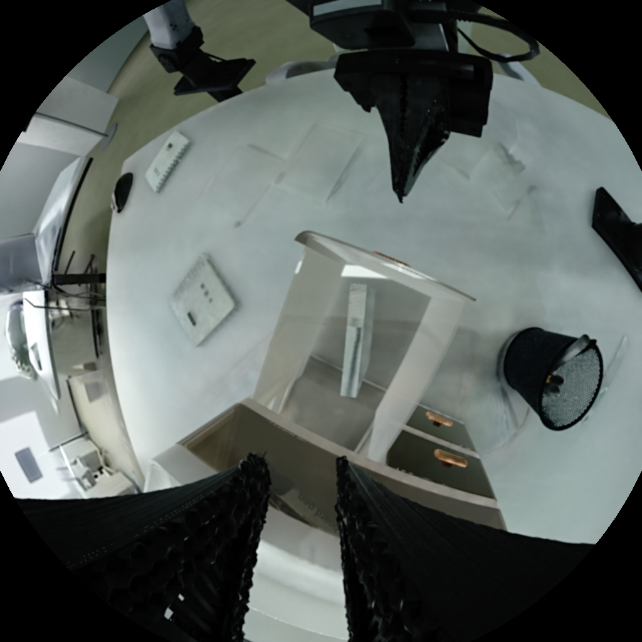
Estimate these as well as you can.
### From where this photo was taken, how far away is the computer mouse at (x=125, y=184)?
around 35.0 centimeters

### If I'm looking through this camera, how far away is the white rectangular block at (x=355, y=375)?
around 16.3 centimeters

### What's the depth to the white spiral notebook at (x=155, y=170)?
around 32.7 centimeters

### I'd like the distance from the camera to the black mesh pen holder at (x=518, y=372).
around 18.5 centimeters

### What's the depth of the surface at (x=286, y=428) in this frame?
around 14.5 centimeters

